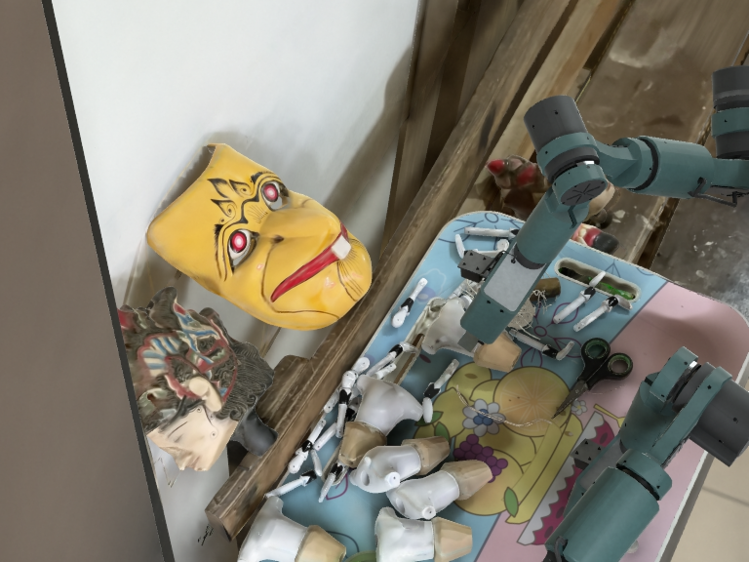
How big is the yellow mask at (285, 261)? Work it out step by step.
Real span ≈ 22.5 cm
Opposite edges: (183, 192), (351, 306)
Span in pixels = √((351 - 183)² + (306 - 192)²) = 203 px
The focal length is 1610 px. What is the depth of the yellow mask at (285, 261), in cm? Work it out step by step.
Distance = focal length · real span / span in pixels = 1610 · 22.5 / 203 = 178.4 cm
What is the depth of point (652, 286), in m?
1.918
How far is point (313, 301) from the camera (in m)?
1.784
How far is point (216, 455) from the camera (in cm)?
164.5
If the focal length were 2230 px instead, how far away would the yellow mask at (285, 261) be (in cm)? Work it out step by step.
Distance = focal length · real span / span in pixels = 2230 · 22.5 / 203 = 247.2 cm
